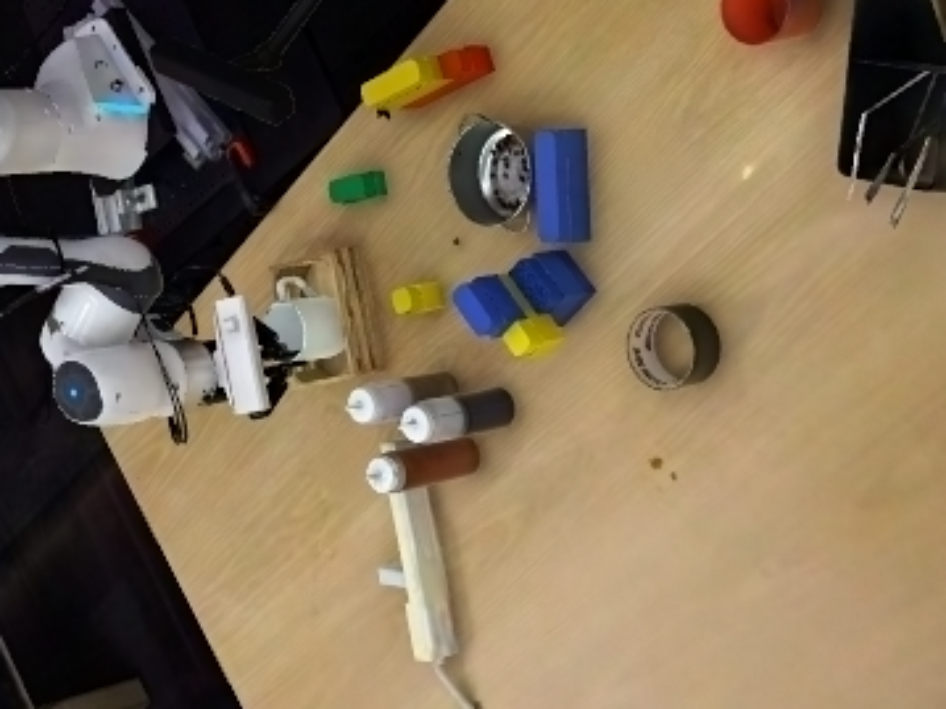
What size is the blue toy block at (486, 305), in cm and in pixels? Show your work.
True span ~ 6.5 cm
Endpoints: (470, 282), (505, 331)
Apparent span = sqrt((505 - 470)**2 + (331 - 282)**2) = 60 px
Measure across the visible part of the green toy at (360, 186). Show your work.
True span ~ 7.0 cm
Endpoints: (329, 192), (384, 183)
Apparent span = sqrt((384 - 329)**2 + (192 - 183)**2) = 56 px
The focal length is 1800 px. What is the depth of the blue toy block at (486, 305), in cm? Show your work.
Distance = focal length * true span / apparent span = 1800 * 6.5 / 60 = 195.0 cm
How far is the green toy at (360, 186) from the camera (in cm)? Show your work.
Distance = focal length * true span / apparent span = 1800 * 7.0 / 56 = 225.0 cm
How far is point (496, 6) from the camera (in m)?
2.089
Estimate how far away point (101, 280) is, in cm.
196.8
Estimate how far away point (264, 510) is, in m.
2.405
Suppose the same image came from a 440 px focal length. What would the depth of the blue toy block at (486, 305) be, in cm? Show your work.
Distance = focal length * true span / apparent span = 440 * 6.5 / 60 = 47.7 cm
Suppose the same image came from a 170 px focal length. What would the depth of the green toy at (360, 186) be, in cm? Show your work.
Distance = focal length * true span / apparent span = 170 * 7.0 / 56 = 21.2 cm
